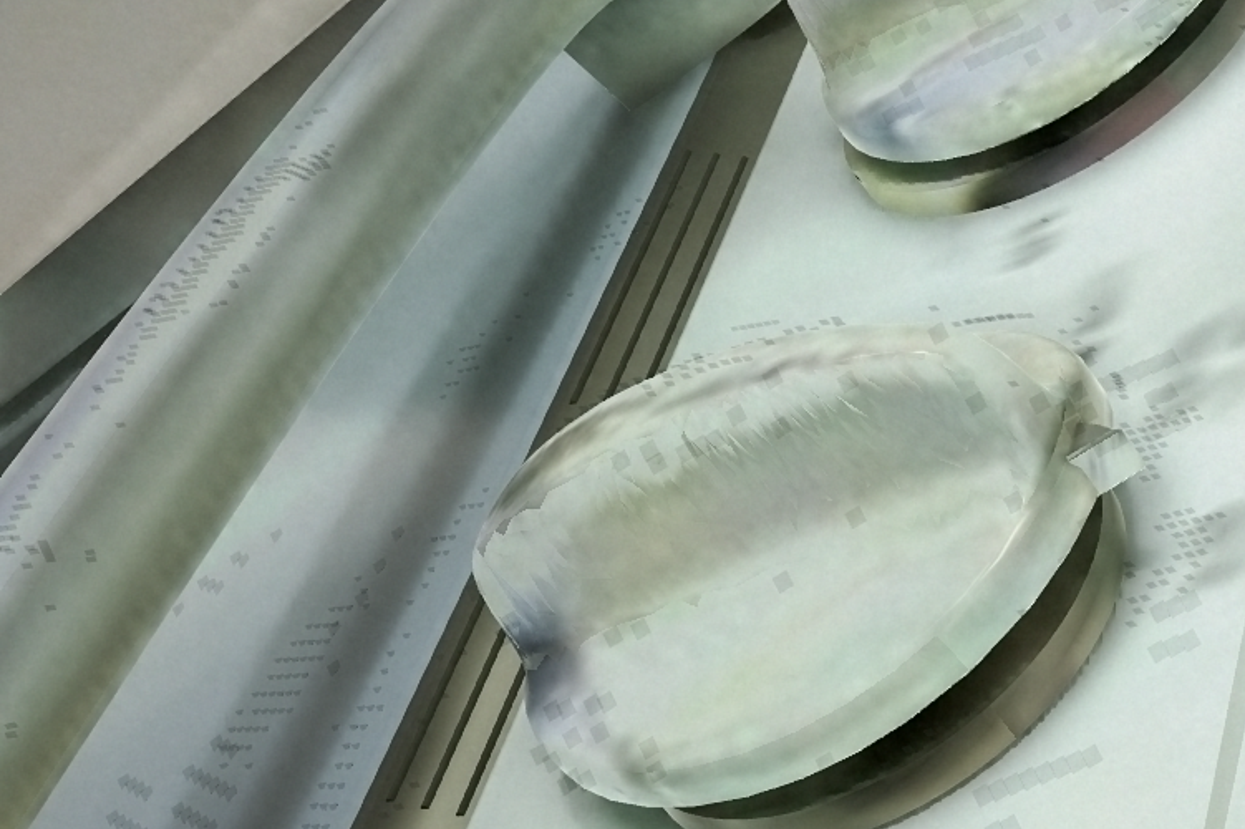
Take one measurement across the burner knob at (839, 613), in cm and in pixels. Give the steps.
Actual size ≈ 4.1 cm
Edges: (735, 346), (916, 808)
Size in pixels = √((916 − 735)² + (808 − 346)²) = 496 px
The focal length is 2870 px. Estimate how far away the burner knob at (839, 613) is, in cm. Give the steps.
Distance = focal length × actual size / size in pixels = 2870 × 4.1 / 496 = 23.7 cm
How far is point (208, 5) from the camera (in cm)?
54.5
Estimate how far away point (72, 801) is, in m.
0.385
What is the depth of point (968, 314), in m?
0.292
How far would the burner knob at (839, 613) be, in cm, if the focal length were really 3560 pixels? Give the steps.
Distance = focal length × actual size / size in pixels = 3560 × 4.1 / 496 = 29.4 cm
